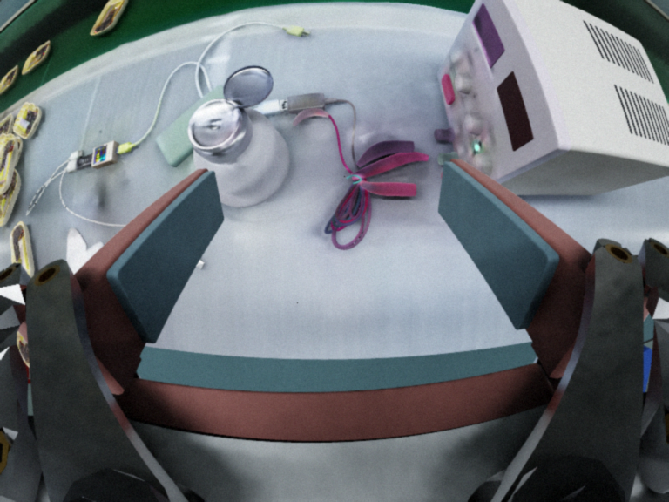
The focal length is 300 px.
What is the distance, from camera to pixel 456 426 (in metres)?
0.021

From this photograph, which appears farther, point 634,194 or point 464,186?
point 634,194

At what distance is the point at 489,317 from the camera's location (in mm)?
269

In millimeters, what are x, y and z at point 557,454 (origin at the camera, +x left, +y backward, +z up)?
(-16, -13, -15)

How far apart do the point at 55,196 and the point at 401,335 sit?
485 mm

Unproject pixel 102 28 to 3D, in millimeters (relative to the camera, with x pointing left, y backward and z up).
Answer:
(389, -282, 373)

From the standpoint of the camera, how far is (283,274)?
273mm

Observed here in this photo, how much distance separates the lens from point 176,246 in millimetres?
67

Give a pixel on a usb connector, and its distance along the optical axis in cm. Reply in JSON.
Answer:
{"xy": [267, 106], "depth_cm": 26.8}

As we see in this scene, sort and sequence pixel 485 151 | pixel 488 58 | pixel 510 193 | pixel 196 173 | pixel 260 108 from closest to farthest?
1. pixel 510 193
2. pixel 196 173
3. pixel 488 58
4. pixel 485 151
5. pixel 260 108

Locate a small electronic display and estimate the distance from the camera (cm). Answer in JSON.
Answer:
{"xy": [104, 152], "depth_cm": 26.7}

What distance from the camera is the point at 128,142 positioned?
0.886 ft

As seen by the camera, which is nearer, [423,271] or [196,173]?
[196,173]

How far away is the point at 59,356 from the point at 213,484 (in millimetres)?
22

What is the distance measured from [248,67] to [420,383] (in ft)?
1.053

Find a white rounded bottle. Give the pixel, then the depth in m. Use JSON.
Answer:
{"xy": [219, 132], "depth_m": 0.186}

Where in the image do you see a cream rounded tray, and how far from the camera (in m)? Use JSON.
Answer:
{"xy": [33, 115], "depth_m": 0.268}

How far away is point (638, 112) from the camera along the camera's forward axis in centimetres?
12.0

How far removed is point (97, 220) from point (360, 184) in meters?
0.314

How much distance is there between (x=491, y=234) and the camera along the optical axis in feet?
0.214

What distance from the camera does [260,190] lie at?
251 mm
